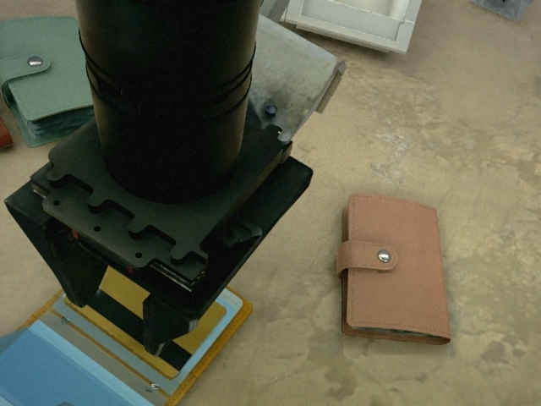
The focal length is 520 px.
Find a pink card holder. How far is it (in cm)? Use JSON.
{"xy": [405, 274], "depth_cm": 37.9}
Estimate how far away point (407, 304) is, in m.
0.366
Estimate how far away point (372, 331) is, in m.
0.369
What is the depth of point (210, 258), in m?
0.221
